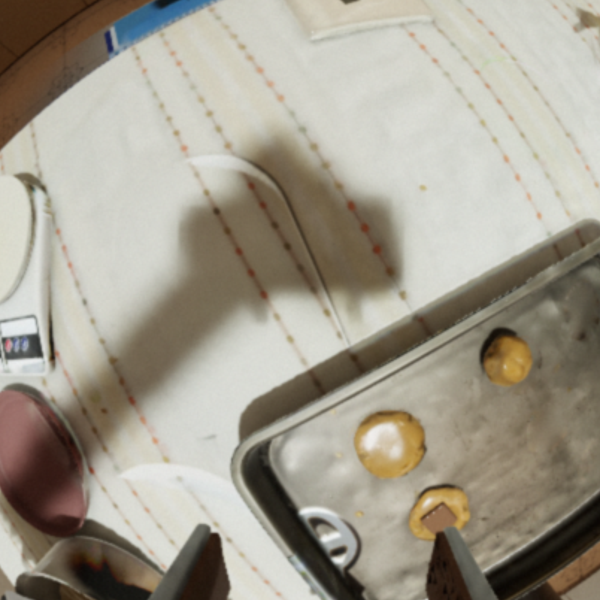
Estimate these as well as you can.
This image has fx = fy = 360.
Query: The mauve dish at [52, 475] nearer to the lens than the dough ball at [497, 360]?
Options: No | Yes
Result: No
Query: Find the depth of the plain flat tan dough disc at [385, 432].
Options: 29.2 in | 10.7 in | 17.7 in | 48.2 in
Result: 10.7 in
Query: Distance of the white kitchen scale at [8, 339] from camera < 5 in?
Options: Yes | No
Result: No
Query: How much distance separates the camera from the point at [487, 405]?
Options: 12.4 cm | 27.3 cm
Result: 27.3 cm
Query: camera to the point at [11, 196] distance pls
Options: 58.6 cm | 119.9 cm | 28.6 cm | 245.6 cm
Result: 28.6 cm
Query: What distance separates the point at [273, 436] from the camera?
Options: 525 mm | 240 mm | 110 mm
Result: 240 mm
